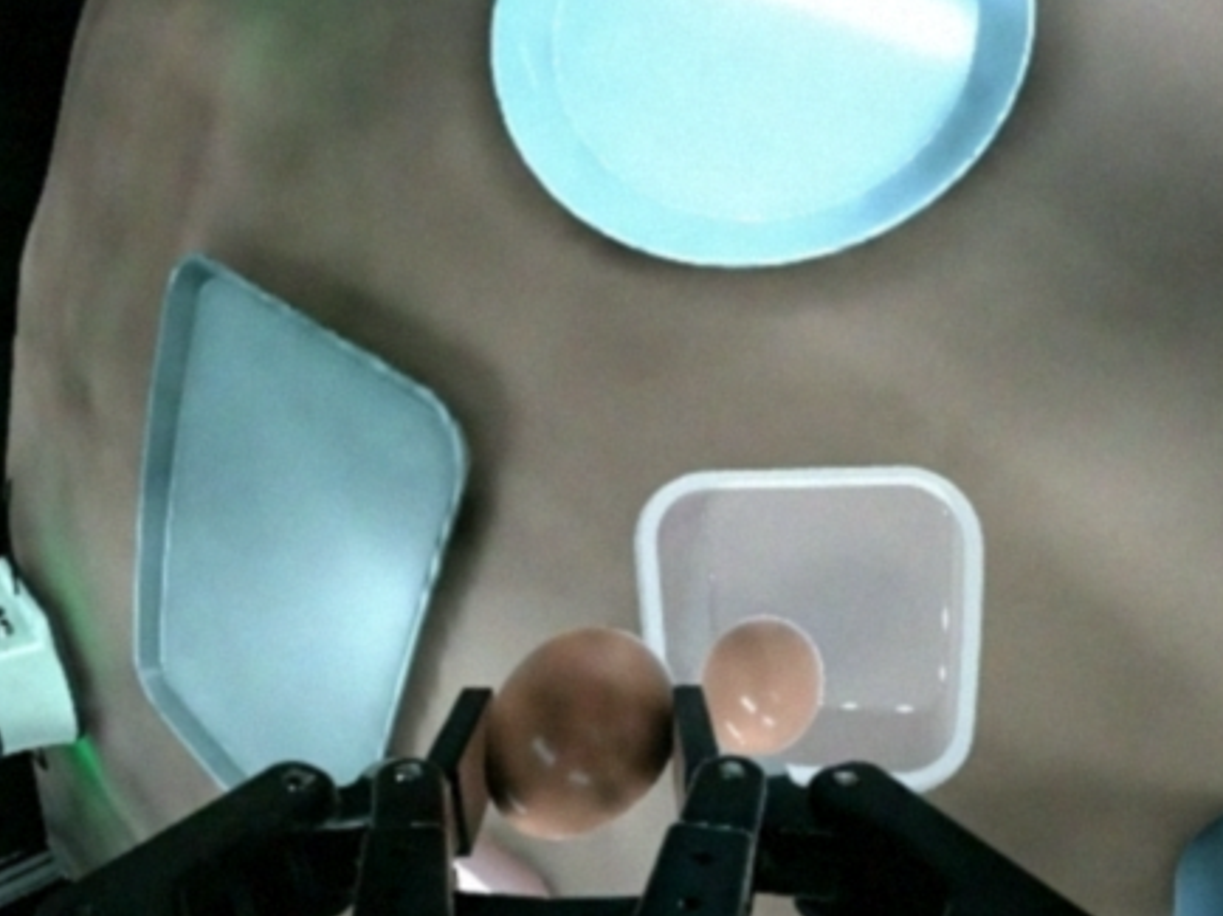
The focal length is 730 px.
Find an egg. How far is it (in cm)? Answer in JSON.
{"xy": [581, 751], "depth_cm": 13.4}
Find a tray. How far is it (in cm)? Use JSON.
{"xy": [235, 610], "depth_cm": 41.1}
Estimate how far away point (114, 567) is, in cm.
50.7
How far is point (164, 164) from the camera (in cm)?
39.3
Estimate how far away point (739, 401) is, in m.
0.245
